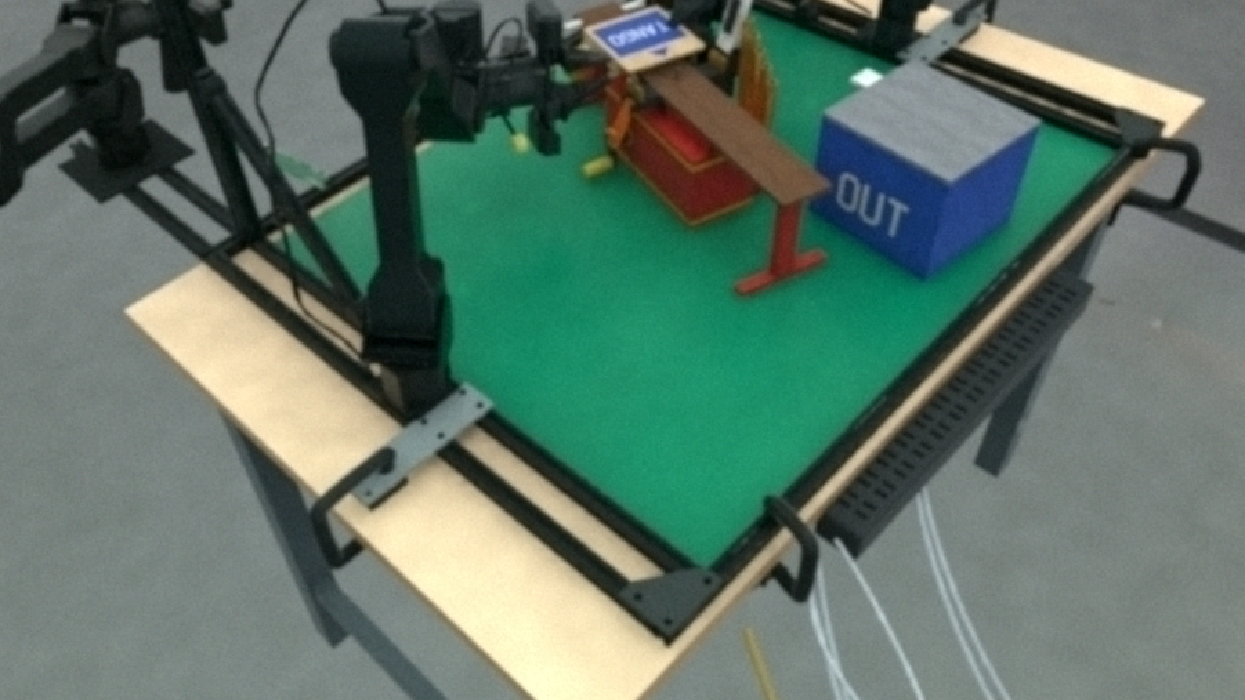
<question>In this image, is the box @ (918, 192) narrower than 0.11 metres?</question>
<answer>Nope</answer>
